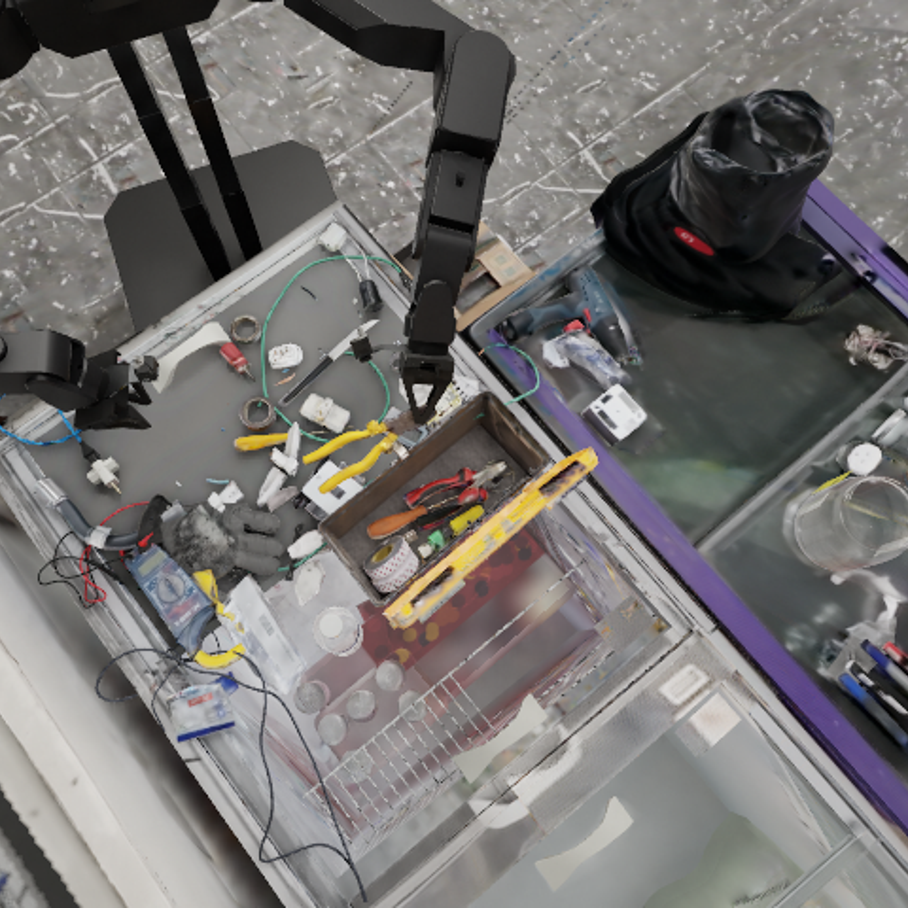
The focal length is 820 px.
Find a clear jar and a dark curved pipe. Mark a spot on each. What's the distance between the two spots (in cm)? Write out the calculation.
Clear jar: pixel (823, 532), depth ≈ 124.2 cm
Dark curved pipe: pixel (97, 536), depth ≈ 127.8 cm
Offset across the image ≈ 111.1 cm
Depth offset = 127.8 - 124.2 = 3.6 cm
Total distance = √(offset across the image² + depth offset²) = √(111.1² + 3.6²) = 111.2 cm
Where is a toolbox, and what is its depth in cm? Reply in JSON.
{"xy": [436, 587], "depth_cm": 100.1}
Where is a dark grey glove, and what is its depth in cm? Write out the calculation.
Location: (220, 545)
Edge pixels: (138, 530), (283, 546)
Size in the image = √((283 - 138)² + (546 - 530)²) = 146 px
Real size ≈ 22.6 cm
Depth = focal length × real size / size in the image = 820 × 22.6 / 146 = 126.9 cm
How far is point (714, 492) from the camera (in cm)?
137.4
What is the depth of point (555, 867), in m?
1.171
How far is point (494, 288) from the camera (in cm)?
212.4
